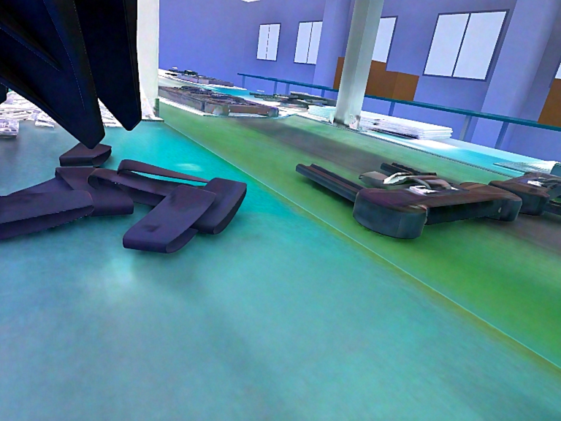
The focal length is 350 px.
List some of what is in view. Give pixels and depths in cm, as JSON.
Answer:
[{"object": "black bracket assembly", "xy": [399, 218], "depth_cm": 23.8}, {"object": "dark rectangular assembly", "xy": [197, 96], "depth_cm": 78.7}]

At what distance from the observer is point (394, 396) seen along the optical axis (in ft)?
0.390

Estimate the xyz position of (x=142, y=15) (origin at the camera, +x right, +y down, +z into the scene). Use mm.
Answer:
(-202, -285, 516)

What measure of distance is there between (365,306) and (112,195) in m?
0.160

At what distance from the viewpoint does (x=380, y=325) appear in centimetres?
15.4

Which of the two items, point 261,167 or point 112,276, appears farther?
point 261,167

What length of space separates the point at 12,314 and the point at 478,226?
0.311 m

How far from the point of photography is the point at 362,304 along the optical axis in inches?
6.56

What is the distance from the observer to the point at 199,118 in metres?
0.656

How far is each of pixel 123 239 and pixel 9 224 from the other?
0.063 meters

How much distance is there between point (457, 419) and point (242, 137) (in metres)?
0.469

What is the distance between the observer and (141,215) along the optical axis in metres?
0.226

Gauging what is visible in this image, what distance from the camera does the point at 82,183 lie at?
0.220 metres

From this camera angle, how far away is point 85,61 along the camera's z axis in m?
0.150

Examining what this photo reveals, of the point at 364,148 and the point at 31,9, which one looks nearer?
the point at 31,9

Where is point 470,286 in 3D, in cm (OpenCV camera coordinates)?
(10.6, 4.2, 19.7)

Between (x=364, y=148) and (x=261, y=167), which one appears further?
(x=364, y=148)

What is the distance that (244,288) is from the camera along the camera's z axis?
0.166 metres
